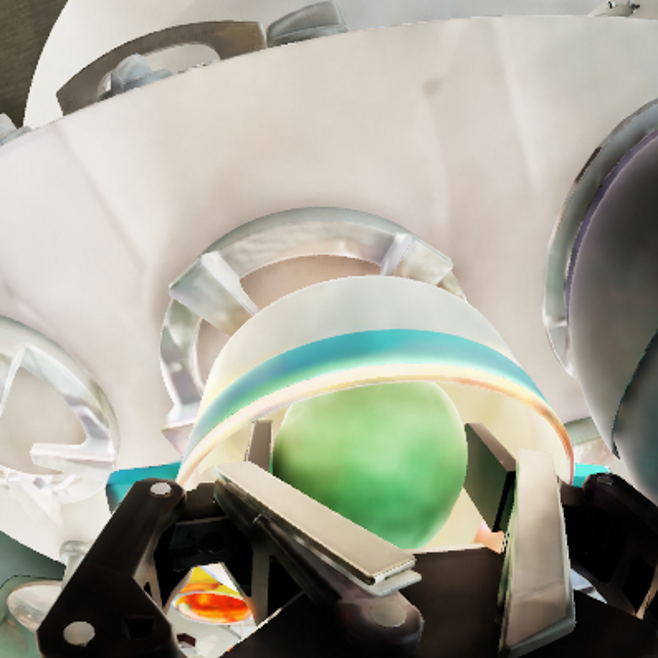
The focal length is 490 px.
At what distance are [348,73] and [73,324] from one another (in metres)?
0.149

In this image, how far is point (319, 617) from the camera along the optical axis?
73 millimetres

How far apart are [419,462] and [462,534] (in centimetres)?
7.9

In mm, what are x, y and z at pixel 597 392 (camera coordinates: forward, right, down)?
(158, 98, 22)

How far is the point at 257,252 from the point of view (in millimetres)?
166

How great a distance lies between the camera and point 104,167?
15.4 centimetres

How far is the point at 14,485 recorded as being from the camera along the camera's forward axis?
210mm

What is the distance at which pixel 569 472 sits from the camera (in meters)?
0.130

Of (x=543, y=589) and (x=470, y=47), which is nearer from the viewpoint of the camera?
(x=543, y=589)

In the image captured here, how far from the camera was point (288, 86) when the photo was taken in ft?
0.479

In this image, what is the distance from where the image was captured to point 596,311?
0.153 meters

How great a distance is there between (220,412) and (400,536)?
6.1cm

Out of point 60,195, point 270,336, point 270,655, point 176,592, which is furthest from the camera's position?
point 60,195

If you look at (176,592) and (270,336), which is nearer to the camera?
(176,592)

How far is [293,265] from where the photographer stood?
18.3 centimetres

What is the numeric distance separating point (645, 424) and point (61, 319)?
226 millimetres

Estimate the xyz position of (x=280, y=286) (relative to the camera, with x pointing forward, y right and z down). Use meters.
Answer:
(0.188, -0.019, -0.016)
